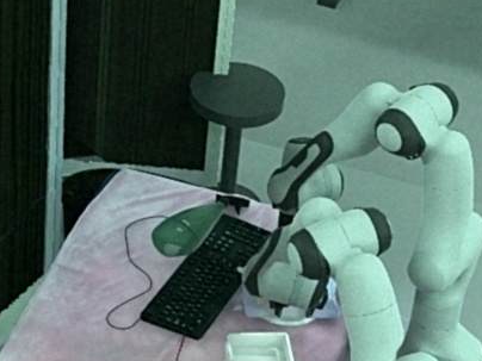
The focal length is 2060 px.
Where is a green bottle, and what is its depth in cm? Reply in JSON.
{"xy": [191, 222], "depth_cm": 497.3}
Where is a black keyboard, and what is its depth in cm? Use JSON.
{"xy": [195, 288], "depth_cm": 488.1}
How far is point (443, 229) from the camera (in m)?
4.49
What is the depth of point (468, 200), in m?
4.49
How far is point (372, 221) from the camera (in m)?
4.17
